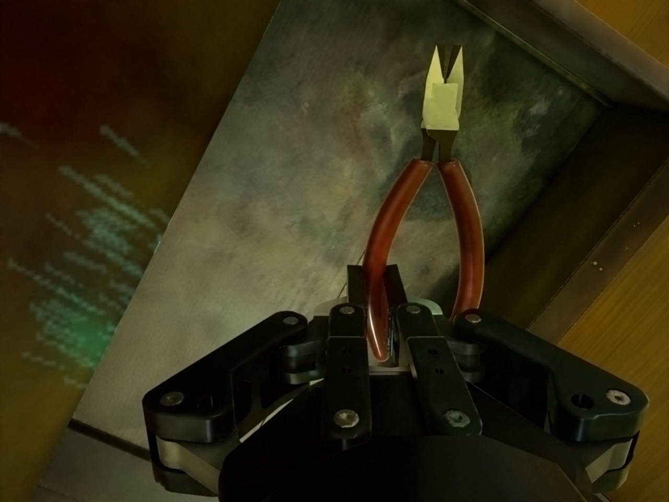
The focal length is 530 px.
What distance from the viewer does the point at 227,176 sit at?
0.34 meters

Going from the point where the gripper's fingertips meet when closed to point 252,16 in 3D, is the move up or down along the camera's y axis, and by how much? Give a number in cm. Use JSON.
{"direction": "up", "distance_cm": 9.5}

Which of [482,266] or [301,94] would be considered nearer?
[482,266]

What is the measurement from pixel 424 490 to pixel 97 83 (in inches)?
5.81

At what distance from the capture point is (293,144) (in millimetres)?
334

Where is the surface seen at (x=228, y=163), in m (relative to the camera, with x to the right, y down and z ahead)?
(-0.068, -0.056, 0.338)

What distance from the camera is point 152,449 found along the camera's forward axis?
141 mm

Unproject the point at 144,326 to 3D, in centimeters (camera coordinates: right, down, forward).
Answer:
(-13.8, 5.4, 38.1)

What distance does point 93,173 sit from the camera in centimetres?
17.9

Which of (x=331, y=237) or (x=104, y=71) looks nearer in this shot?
(x=104, y=71)

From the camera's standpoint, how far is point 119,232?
0.20 metres

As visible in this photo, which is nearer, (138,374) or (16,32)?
(16,32)

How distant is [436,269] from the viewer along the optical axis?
368 millimetres

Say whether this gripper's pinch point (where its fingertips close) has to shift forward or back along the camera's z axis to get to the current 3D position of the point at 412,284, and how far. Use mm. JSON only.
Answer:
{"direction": "forward", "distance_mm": 151}

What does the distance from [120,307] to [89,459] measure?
0.856 feet

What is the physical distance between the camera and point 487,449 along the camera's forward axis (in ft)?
0.28

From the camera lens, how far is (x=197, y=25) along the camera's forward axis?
0.17 m

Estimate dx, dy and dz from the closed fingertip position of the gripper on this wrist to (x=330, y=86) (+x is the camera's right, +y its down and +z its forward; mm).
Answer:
(-18, -115, 100)

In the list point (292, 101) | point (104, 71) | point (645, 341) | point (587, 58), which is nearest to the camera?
point (104, 71)

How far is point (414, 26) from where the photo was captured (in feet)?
1.01

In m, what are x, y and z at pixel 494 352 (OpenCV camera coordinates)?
(0.053, 0.033, 0.174)

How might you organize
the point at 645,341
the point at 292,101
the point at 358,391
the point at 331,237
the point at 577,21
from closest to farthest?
the point at 358,391 → the point at 577,21 → the point at 292,101 → the point at 331,237 → the point at 645,341

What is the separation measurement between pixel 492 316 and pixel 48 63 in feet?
0.50

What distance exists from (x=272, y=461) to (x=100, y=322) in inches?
5.41

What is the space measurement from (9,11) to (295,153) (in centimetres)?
20.9

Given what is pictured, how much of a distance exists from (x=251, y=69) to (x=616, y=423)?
269 millimetres

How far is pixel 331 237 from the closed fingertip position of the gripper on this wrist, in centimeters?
14.0
